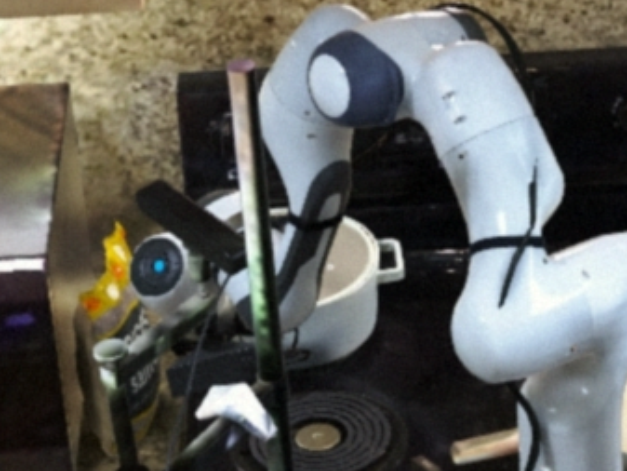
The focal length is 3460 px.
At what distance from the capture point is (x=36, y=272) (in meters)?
4.291

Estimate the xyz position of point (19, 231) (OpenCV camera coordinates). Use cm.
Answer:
(-37.1, -0.5, 436.9)

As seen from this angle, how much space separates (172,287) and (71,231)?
0.667 m

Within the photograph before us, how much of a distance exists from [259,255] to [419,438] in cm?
94.5

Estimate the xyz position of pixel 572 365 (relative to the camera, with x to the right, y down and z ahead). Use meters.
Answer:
(0.274, 0.138, 3.667)

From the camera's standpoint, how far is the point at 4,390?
4387 mm

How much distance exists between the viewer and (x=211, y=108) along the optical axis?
464.3 centimetres

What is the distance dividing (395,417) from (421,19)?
871 millimetres

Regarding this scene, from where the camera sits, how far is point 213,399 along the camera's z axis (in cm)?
358.9

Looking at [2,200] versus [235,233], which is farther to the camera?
[2,200]

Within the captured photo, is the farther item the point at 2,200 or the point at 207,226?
the point at 2,200

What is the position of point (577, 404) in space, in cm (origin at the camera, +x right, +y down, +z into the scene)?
(27.8, 17.8, 364.4)

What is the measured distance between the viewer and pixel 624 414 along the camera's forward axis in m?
4.401

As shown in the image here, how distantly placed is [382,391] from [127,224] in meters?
0.542

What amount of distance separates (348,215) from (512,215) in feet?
3.762

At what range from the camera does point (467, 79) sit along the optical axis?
3.614m

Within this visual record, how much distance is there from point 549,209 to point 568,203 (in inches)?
43.29

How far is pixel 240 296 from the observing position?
3.969 m

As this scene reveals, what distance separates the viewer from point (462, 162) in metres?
3.612

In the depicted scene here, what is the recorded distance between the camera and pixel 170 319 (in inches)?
143.05
